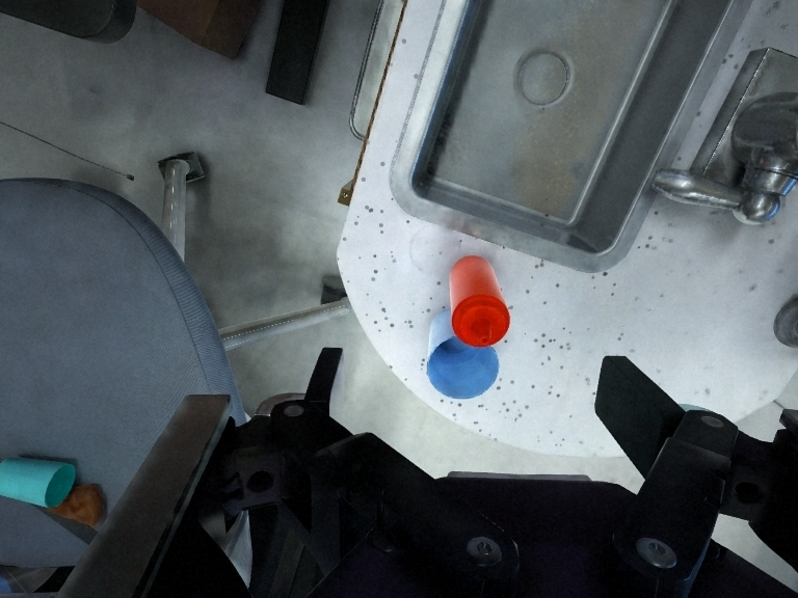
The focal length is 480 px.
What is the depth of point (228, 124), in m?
0.86
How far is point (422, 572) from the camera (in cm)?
7.3
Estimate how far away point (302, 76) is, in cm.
79.0
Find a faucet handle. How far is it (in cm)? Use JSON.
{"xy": [751, 212], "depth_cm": 29.7}
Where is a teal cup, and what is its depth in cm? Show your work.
Location: (32, 487)
Endpoints: (34, 503), (39, 460)
Size in the image = sqrt((39 - 34)**2 + (503 - 460)**2) = 43 px
Physical size ~ 4.6 cm
Distance from the camera = focal length * physical size / size in the image = 480 * 4.6 / 43 = 51.3 cm
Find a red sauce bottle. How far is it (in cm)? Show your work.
Location: (475, 275)
Endpoints: (451, 302), (503, 299)
Size in the image = sqrt((503 - 451)**2 + (302 - 299)**2) = 52 px
Physical size ~ 3.3 cm
Distance from the camera = focal length * physical size / size in the image = 480 * 3.3 / 52 = 30.5 cm
